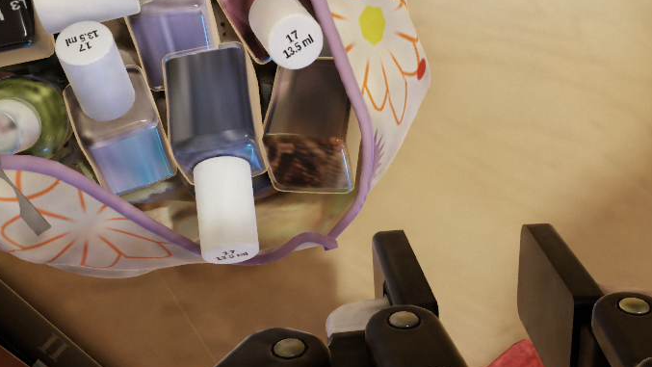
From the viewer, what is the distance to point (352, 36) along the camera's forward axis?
0.237 m

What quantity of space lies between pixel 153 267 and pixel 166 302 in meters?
0.074

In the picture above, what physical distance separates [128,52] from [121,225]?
0.070 meters

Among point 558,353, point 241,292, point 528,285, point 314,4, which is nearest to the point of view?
point 558,353

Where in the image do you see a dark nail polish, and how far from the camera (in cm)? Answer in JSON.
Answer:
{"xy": [227, 124], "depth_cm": 23.6}

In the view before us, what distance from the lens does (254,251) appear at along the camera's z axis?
9.23 inches

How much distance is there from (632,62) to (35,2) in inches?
8.84

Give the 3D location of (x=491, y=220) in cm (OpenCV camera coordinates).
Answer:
(6.9, 1.5, 33.3)

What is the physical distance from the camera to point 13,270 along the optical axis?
1.098 feet

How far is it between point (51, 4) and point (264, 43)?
0.204 ft

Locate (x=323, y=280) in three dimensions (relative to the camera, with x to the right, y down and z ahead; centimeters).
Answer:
(-0.1, 4.1, 33.8)

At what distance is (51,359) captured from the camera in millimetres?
316

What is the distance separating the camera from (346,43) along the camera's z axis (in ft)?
0.769

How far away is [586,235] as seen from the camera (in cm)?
33.6

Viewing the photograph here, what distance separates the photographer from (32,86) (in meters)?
0.259

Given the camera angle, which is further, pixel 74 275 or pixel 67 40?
pixel 74 275

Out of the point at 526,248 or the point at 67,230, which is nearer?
the point at 526,248

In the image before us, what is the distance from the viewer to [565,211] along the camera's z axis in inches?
13.12
